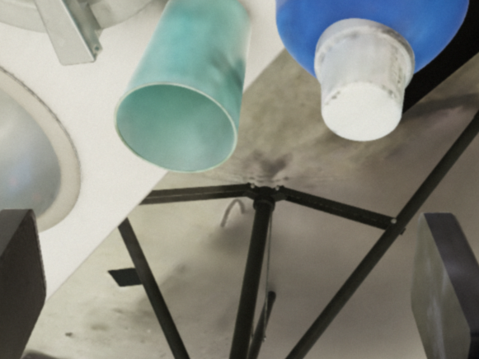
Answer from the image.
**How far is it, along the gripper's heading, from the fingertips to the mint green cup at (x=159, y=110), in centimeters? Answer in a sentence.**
The gripper's remaining advance to be level with the mint green cup at (x=159, y=110) is 15.2 centimeters.

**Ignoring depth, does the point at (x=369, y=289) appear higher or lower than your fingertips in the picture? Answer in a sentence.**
The point at (x=369, y=289) is lower in the picture.

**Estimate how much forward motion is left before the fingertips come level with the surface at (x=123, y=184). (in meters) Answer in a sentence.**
Moving straight along its axis, the tool tip reaches the level of the surface at (x=123, y=184) after 0.231 meters.

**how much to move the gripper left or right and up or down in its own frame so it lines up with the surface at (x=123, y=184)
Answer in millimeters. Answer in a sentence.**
The sideways and vertical offset from the gripper's axis to the surface at (x=123, y=184) is 71 millimeters to the left and 109 millimeters down.

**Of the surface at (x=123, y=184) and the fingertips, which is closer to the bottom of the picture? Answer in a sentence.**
The fingertips are nearer the bottom of the picture than the surface at (x=123, y=184).

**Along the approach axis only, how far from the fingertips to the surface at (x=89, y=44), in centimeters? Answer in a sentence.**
Counting only the direction the gripper points, the surface at (x=89, y=44) is ahead of the jaw tips by 16.4 centimeters.

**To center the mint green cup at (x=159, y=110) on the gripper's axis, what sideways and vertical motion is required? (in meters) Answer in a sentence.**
In the end effector's frame, pointing the fingers straight at the mint green cup at (x=159, y=110) calls for a shift of 0.036 meters to the left and 0.033 meters down.

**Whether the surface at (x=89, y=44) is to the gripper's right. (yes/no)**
No.

